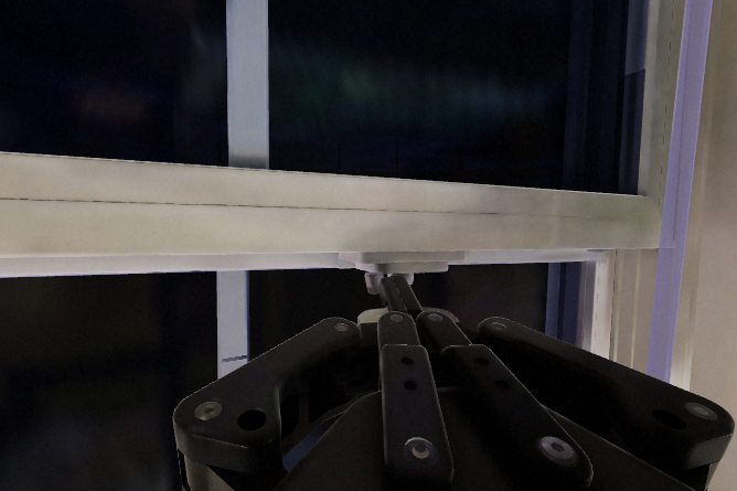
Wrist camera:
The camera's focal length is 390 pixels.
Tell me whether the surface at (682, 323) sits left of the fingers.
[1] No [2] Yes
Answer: 1
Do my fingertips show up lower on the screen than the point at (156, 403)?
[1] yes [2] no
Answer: 2
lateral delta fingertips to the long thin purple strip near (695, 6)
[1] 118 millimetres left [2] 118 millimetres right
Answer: 2
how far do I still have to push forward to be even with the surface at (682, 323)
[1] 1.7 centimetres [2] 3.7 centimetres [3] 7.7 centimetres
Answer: 3
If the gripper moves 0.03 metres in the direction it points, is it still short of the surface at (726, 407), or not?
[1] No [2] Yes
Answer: 2
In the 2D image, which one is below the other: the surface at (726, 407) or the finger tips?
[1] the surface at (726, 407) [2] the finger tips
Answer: 1
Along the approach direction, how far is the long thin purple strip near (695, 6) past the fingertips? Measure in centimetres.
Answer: 1.7 centimetres
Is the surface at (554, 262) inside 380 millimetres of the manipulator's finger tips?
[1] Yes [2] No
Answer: 1
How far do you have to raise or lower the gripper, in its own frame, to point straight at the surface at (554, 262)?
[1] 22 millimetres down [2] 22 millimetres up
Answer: 1
